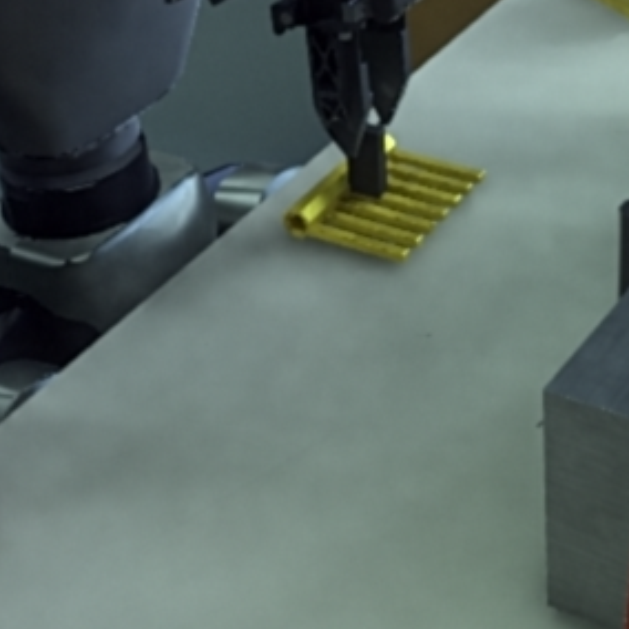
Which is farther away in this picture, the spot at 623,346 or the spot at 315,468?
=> The spot at 315,468 is the more distant one.
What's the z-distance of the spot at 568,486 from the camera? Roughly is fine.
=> It's roughly 0.52 m from the lens.
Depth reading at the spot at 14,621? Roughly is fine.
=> Its depth is about 0.58 m.
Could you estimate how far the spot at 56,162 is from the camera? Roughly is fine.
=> I'd estimate 0.86 m.
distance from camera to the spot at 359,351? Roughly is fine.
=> Approximately 0.70 m.
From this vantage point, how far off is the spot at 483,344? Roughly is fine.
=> It's about 0.69 m away.
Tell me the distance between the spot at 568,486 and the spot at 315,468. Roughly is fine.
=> About 0.14 m, straight-line.
